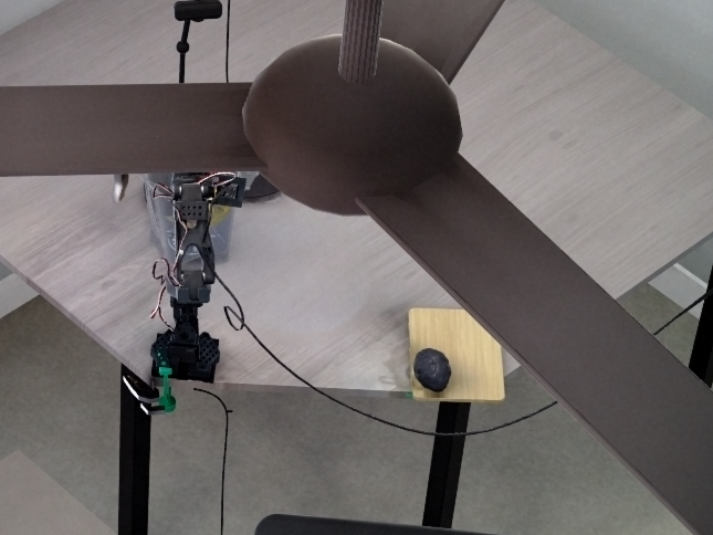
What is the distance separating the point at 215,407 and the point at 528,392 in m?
0.626

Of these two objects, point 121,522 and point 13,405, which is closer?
point 121,522

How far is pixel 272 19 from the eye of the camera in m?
4.967

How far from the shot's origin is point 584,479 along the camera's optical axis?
17.105 ft

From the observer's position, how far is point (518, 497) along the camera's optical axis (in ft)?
16.955

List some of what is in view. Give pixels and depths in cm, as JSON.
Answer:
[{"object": "avocado", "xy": [438, 368], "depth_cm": 430.2}]

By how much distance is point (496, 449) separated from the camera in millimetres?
5251

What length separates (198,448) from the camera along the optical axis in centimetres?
519.6

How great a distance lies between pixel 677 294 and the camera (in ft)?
18.228

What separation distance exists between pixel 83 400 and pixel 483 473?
0.792 m

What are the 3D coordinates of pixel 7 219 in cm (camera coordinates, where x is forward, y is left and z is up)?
(454.7, 58.9, 8.1)

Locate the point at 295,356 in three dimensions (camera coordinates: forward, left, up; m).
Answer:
(4.374, 0.099, -0.144)

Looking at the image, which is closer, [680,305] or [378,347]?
[378,347]

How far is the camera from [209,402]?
528.1 cm

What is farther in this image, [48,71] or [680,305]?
[680,305]

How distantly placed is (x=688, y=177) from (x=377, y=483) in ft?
2.934

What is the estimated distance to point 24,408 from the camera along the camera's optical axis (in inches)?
206.12

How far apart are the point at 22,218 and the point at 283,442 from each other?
2.946 feet
